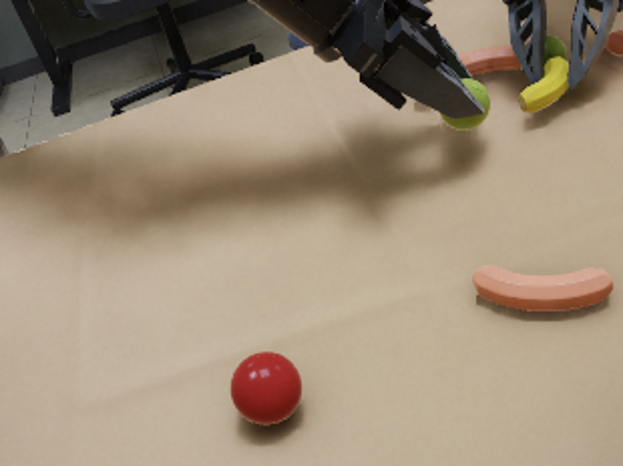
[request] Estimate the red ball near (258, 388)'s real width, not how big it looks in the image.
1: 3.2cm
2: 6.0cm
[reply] 1
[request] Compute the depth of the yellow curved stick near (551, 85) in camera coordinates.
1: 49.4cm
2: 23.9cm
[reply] 1
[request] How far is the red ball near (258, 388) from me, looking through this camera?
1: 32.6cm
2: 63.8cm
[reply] 1
